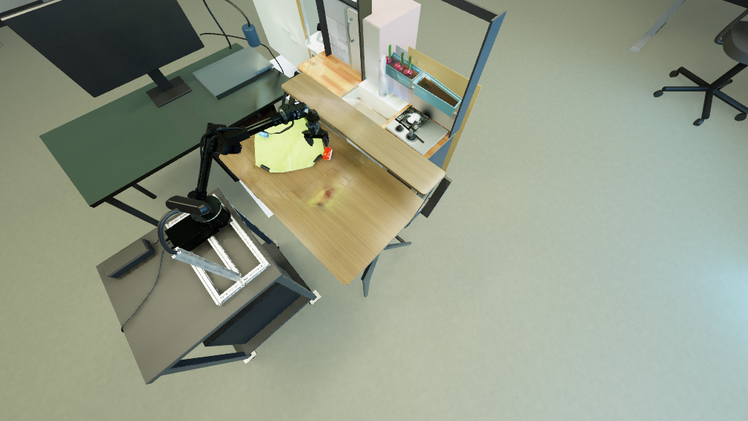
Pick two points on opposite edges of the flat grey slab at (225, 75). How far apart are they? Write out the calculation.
Physical size: about 36.5 cm
Edge pixels: (204, 86), (264, 57)
Apparent size = sqrt((264 - 204)^2 + (86 - 57)^2) = 67 px
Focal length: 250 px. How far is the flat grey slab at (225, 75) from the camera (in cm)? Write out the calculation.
Distance from the camera = focal length * physical size / apparent size = 250 * 36.5 / 67 = 136.2 cm
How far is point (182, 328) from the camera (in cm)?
79.7
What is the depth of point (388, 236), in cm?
91.1
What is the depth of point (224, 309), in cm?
82.0
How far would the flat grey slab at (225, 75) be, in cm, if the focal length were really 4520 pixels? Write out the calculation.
Distance from the camera = focal length * physical size / apparent size = 4520 * 36.5 / 67 = 2462.4 cm
